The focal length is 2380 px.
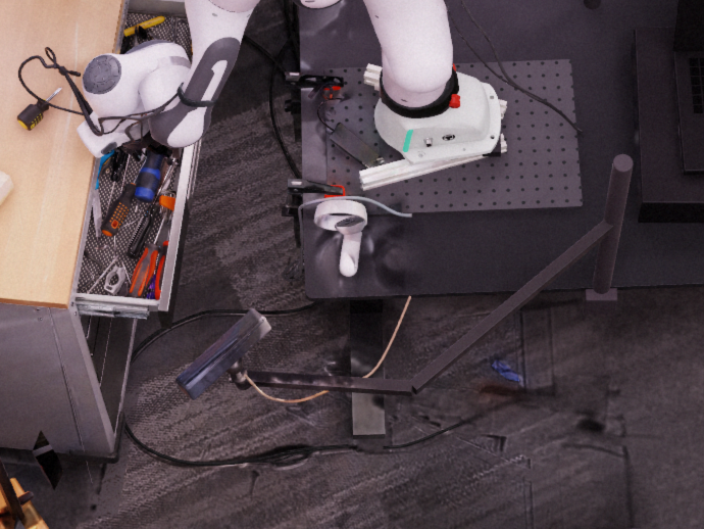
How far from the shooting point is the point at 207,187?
507.8cm

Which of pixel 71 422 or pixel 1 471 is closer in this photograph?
pixel 1 471

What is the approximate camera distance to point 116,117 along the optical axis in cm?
388.7

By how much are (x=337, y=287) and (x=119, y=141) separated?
18.44 inches

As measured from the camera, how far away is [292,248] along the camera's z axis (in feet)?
16.439

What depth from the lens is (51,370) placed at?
4.265m

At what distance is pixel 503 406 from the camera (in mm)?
4846

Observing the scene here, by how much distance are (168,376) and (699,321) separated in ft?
3.605

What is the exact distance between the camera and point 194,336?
16.168 feet

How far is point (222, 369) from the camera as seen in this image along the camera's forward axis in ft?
12.186

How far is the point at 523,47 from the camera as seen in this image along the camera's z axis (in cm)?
435.5

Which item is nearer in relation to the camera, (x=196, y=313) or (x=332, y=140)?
(x=332, y=140)

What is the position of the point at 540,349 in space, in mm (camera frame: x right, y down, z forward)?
(387, 175, 4899)

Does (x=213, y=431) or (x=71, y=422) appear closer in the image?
(x=71, y=422)

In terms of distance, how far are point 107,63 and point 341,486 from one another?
1256 millimetres

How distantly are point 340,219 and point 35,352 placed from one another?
58.7 centimetres

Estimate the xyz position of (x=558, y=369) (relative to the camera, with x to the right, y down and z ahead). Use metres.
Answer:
(0.423, 0.214, 4.879)
